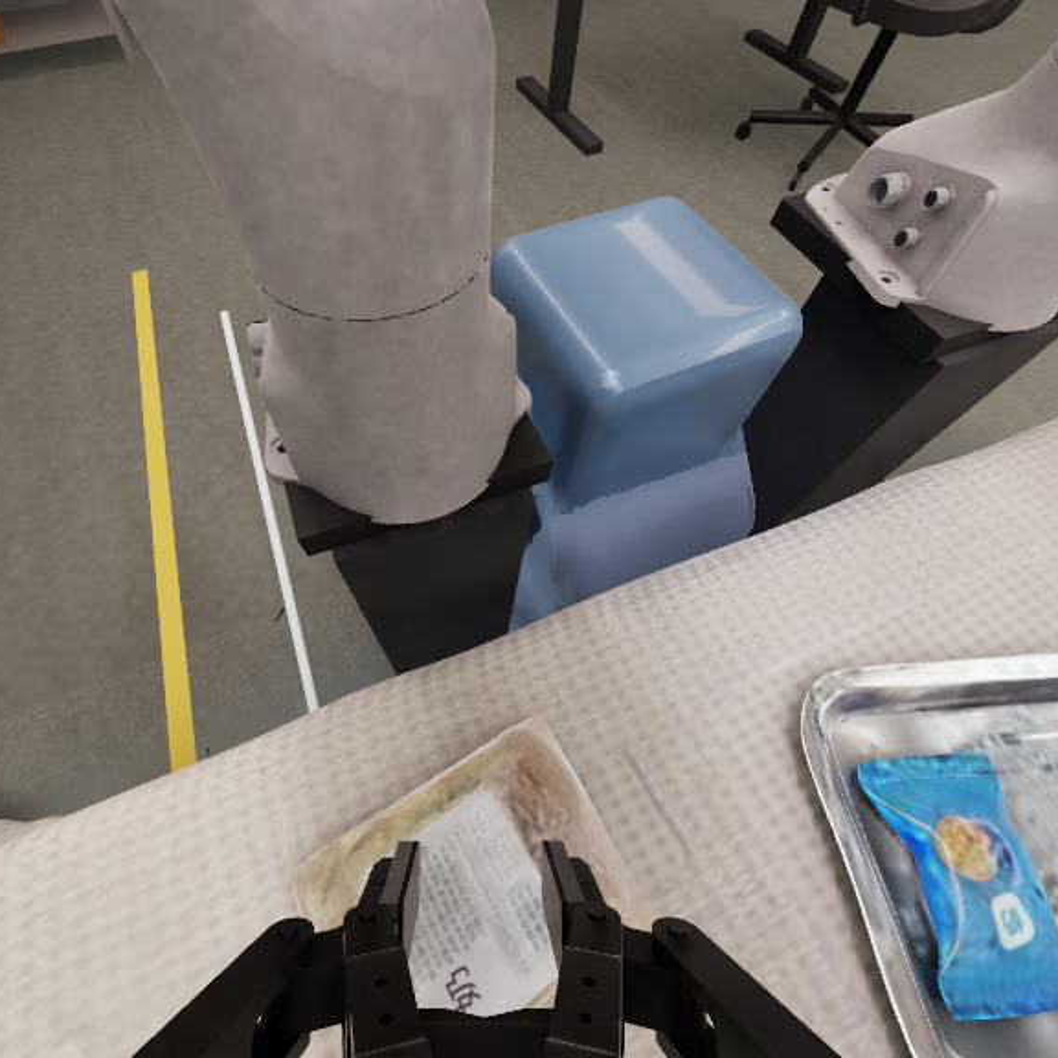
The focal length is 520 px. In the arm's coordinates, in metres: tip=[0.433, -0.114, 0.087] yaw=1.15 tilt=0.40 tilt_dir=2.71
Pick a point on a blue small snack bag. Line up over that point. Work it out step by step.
Blue small snack bag: at (1011, 930)
Spot straight below the gripper: (478, 864)
Error right in the image ≈ 0.232 m
Error up in the image ≈ -0.027 m
Image right, in the arm's axes = (cos(yaw), sin(yaw)) = (cos(1.15), sin(1.15)) = (0.408, 0.913)
Image up, in the arm's axes = (-sin(yaw), cos(yaw)) = (-0.913, 0.408)
Move = error right × image right + error up × image up = 0.232 × (0.408, 0.913) + (-0.027) × (-0.913, 0.408) = (0.119, 0.201) m
Goal = tip + move = (0.433, -0.114) + (0.119, 0.201) = (0.552, 0.087) m
Length of the move = √(0.119² + 0.201²) = 0.234 m
Lined up to begin with (within 0.02 m)? 0.234 ≥ 0.02, so no
